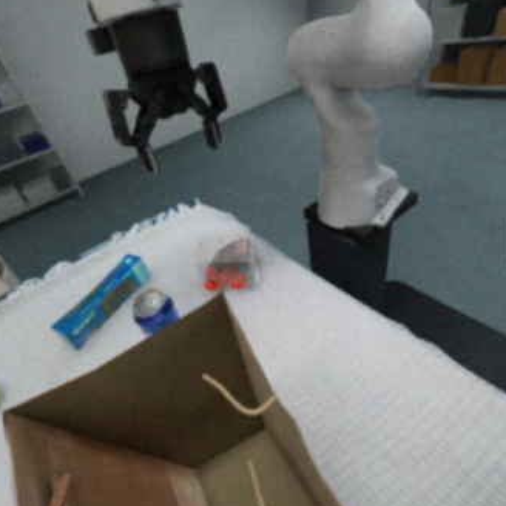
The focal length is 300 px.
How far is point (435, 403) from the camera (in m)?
0.377
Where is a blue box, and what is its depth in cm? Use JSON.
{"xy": [80, 324], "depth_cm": 56.5}
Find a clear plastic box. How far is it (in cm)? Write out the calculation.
Position in the image: (218, 269)
Edge pixels: (194, 262), (260, 262)
Size in the image = 260 - 194 = 66 px
Real size ≈ 13.5 cm
Distance = focal length × real size / size in the image = 300 × 13.5 / 66 = 61.4 cm
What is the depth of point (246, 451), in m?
0.380
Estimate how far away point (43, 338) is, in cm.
61.4
